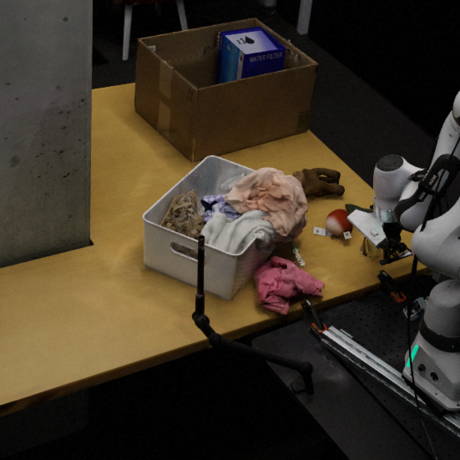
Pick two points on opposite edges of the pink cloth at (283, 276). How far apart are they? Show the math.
Actual span ≈ 14.2 cm
Edges: (274, 256), (296, 302)
Span in the image = √((296 - 274)² + (302 - 256)²) = 51 px
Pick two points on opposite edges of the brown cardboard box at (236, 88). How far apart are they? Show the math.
Actual span ≈ 61.3 cm
Edges: (134, 106), (317, 74)
Span in the image = √((317 - 134)² + (106 - 74)²) = 186 px
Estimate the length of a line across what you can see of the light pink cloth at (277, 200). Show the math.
Actual span ≈ 20.1 cm
Edges: (238, 180), (305, 215)
Span in the image = √((305 - 238)² + (215 - 180)²) = 76 px
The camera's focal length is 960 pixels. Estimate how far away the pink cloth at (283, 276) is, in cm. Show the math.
Depth = focal length × actual span / span in the image = 960 × 14.2 / 51 = 267.3 cm
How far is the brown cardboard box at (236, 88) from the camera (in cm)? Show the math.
Depth = focal length × actual span / span in the image = 960 × 61.3 / 186 = 316.4 cm
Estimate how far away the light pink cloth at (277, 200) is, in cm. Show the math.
Depth = focal length × actual span / span in the image = 960 × 20.1 / 76 = 253.9 cm
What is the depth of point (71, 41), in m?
2.222
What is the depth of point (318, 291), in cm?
255.0
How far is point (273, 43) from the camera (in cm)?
324.5
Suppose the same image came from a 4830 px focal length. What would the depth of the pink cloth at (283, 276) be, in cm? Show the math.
Depth = focal length × actual span / span in the image = 4830 × 14.2 / 51 = 1344.8 cm
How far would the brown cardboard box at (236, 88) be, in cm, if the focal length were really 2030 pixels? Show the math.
Depth = focal length × actual span / span in the image = 2030 × 61.3 / 186 = 669.0 cm
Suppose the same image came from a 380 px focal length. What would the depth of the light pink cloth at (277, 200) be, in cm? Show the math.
Depth = focal length × actual span / span in the image = 380 × 20.1 / 76 = 100.5 cm
